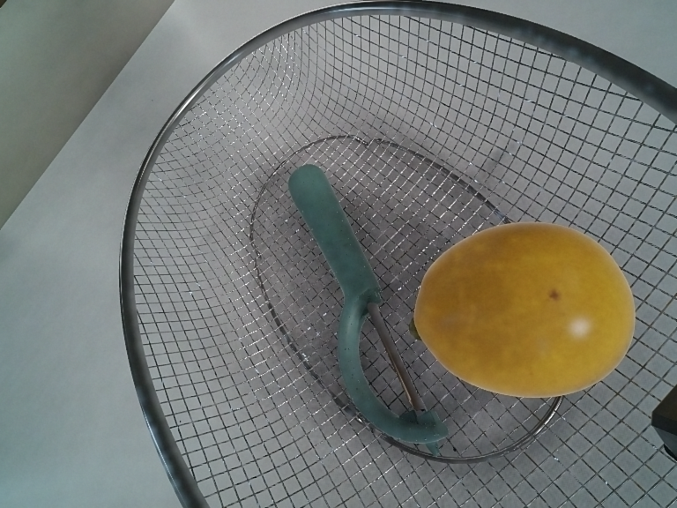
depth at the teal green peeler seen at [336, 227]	18.6 cm
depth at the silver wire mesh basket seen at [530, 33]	13.5 cm
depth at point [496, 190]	19.0 cm
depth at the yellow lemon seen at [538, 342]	9.7 cm
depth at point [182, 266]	27.7 cm
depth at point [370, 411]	14.9 cm
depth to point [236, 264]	25.3 cm
